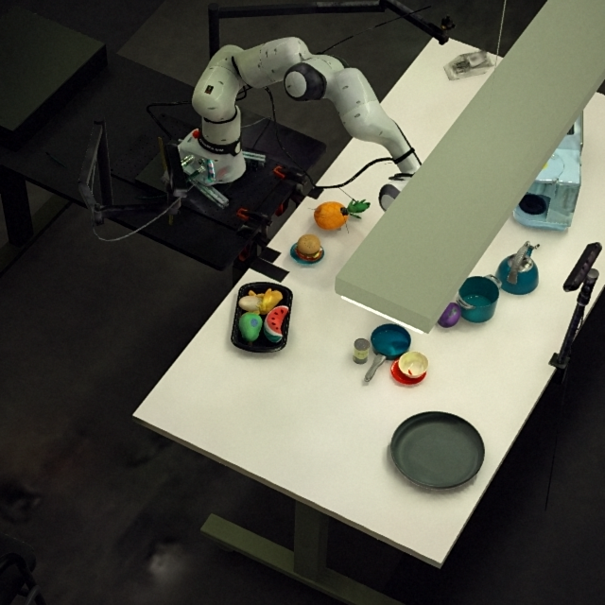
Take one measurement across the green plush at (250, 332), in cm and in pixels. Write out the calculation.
Real span: about 8.8 cm
Endpoints: (250, 313), (250, 345)
Span in the image = 345 - 313 = 32 px
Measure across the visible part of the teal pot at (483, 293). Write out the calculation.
Real span: about 13.4 cm
Endpoints: (471, 322), (482, 277)
Span in the image = sqrt((482 - 471)^2 + (322 - 277)^2) = 46 px
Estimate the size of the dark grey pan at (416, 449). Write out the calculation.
Real span: about 24.5 cm
Endpoints: (390, 450), (484, 450)
Span in the image = 484 - 390 = 94 px
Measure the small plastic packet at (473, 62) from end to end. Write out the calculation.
Real span: about 17.4 cm
Endpoints: (444, 70), (493, 58)
Span in the image = sqrt((493 - 444)^2 + (70 - 58)^2) = 50 px
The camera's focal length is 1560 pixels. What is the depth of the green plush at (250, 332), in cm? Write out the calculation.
Distance = focal length * real span / span in the image = 1560 * 8.8 / 32 = 429.0 cm
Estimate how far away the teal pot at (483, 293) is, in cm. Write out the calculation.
Distance = focal length * real span / span in the image = 1560 * 13.4 / 46 = 454.4 cm
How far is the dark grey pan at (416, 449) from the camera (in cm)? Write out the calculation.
Distance = focal length * real span / span in the image = 1560 * 24.5 / 94 = 406.6 cm
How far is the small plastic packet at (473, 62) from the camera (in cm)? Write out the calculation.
Distance = focal length * real span / span in the image = 1560 * 17.4 / 50 = 542.9 cm
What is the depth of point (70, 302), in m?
5.39
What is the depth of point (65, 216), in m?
5.67
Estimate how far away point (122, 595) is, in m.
4.65
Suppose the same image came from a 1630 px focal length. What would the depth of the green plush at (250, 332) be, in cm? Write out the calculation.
Distance = focal length * real span / span in the image = 1630 * 8.8 / 32 = 448.3 cm
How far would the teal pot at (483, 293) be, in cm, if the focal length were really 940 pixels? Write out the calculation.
Distance = focal length * real span / span in the image = 940 * 13.4 / 46 = 273.8 cm
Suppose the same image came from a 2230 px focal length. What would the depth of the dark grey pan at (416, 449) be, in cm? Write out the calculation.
Distance = focal length * real span / span in the image = 2230 * 24.5 / 94 = 581.2 cm
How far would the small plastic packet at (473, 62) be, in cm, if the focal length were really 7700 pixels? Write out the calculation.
Distance = focal length * real span / span in the image = 7700 * 17.4 / 50 = 2679.6 cm
